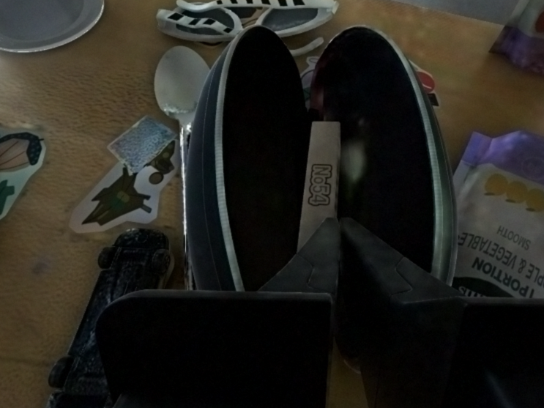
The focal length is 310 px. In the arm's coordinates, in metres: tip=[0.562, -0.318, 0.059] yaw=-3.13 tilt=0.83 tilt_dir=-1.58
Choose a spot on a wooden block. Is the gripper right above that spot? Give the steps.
Wooden block: pixel (318, 200)
Going straight down, the gripper lands at: (332, 243)
Error right in the image ≈ -0.006 m
Error up in the image ≈ 0.019 m
Image right, in the arm's axes = (cos(yaw), sin(yaw)) = (cos(-3.13), sin(-3.13)) = (-1.000, -0.012)
Image up, in the arm's axes = (-sin(yaw), cos(yaw)) = (0.012, -1.000)
Move = error right × image right + error up × image up = -0.006 × (-1.000, -0.012) + 0.019 × (0.012, -1.000) = (0.006, -0.019) m
New position = tip + move = (0.562, -0.318) + (0.006, -0.019) = (0.568, -0.337) m
Length of the move = √(0.006² + (-0.019)²) = 0.01992 m
Lined up (within 0.02 m)? 0.01992 < 0.02, so yes
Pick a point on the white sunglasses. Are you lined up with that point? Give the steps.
White sunglasses: pixel (310, 14)
Going straight down, the gripper lands at: (332, 243)
Error right in the image ≈ -0.011 m
Error up in the image ≈ 0.170 m
Image right, in the arm's axes = (cos(yaw), sin(yaw)) = (cos(-3.13), sin(-3.13)) = (-1.000, -0.012)
Image up, in the arm's axes = (-sin(yaw), cos(yaw)) = (0.012, -1.000)
Move = error right × image right + error up × image up = -0.011 × (-1.000, -0.012) + 0.170 × (0.012, -1.000) = (0.013, -0.170) m
New position = tip + move = (0.562, -0.318) + (0.013, -0.170) = (0.575, -0.488) m
Length of the move = √(0.013² + (-0.170)²) = 0.170 m
Lined up (within 0.02 m)? 0.170 ≥ 0.02, so no
